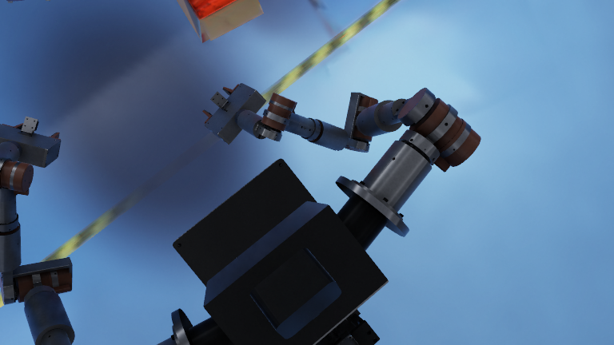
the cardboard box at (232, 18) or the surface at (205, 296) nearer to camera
The surface at (205, 296)
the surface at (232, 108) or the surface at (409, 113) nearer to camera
The surface at (409, 113)
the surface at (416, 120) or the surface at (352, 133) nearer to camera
The surface at (416, 120)
